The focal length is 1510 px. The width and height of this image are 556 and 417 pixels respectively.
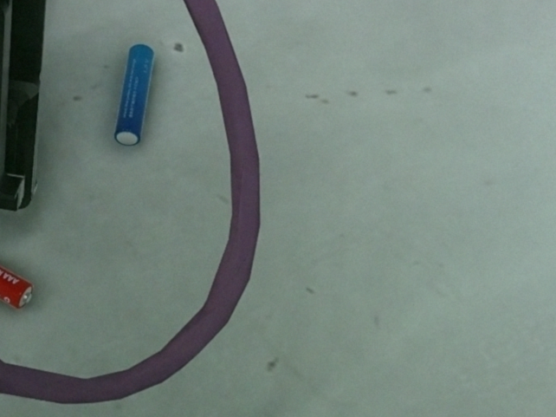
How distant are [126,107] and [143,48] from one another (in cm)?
3.0

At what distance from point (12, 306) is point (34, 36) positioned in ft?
0.32

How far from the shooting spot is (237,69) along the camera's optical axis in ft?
1.10

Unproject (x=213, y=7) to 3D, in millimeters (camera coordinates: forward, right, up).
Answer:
(334, -14, 45)

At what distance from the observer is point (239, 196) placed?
1.116ft

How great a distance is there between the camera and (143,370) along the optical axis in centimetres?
33.3

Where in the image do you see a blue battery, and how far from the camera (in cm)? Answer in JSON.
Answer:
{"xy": [132, 96], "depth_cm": 56.8}

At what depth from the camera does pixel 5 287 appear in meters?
0.52

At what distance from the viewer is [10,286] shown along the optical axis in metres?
0.52

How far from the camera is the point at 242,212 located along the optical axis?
34.0cm

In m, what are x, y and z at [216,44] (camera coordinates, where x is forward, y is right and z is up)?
(0.335, -0.014, 0.036)

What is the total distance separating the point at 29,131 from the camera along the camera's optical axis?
1.610 ft

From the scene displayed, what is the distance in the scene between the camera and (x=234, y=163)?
34.0 cm
